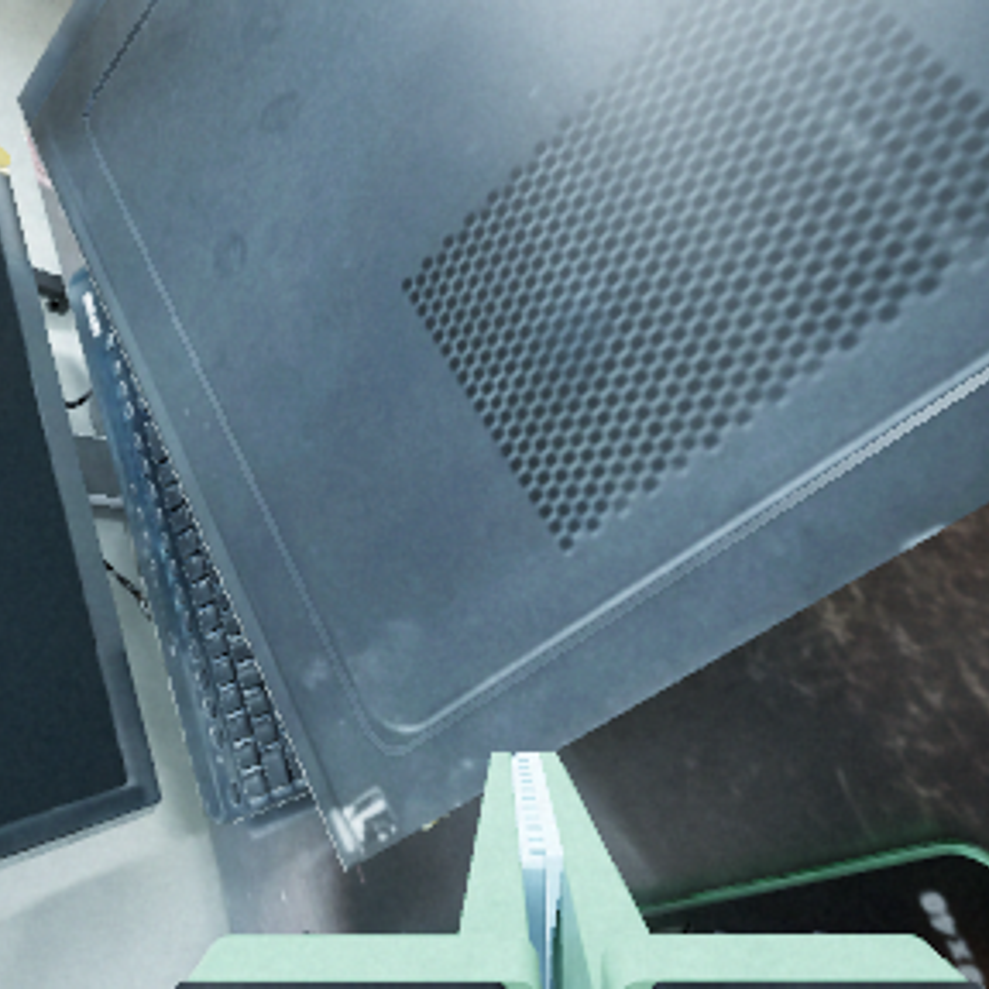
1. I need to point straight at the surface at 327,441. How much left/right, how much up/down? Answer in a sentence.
Lining the jaws up with the surface at 327,441 requires a translation of 6.7 cm to the left and 9.1 cm up.
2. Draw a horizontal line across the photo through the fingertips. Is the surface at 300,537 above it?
Yes.
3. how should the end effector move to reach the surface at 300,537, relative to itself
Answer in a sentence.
Along the gripper's own axes, the surface at 300,537 is offset from the fingertips by 7.9 cm to the left, 5.5 cm up and 13.8 cm forward.
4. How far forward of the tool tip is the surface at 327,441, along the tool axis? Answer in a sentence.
The forward distance from the fingertips along the tool axis to the surface at 327,441 is 13.0 cm.
